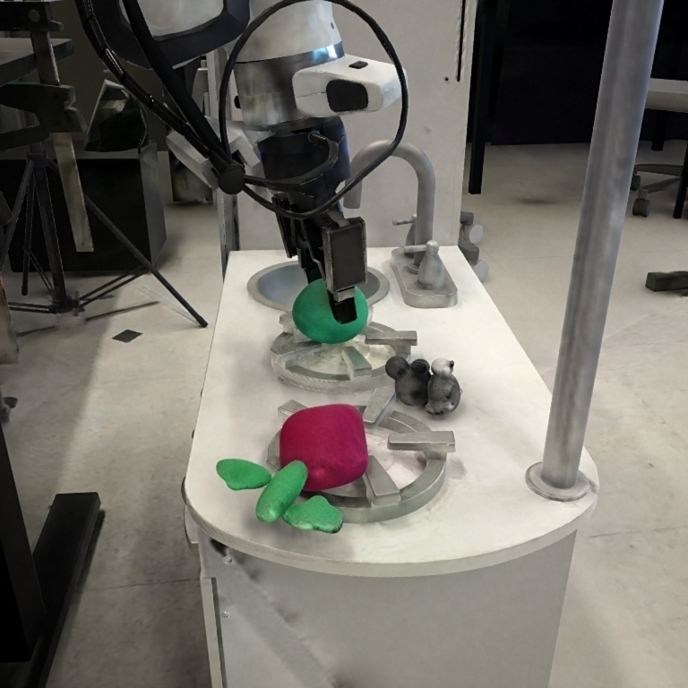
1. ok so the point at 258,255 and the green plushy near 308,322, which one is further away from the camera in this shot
the point at 258,255
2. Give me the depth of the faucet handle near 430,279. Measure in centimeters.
roughly 80.3 centimetres
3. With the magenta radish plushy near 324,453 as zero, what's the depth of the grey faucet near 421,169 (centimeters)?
roughly 33.2 centimetres
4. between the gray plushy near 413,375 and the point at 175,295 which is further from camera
the point at 175,295
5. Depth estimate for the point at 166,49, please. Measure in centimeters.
roughly 50.9 centimetres
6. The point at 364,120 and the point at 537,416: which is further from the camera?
the point at 364,120
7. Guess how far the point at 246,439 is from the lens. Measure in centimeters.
roughly 57.6 centimetres
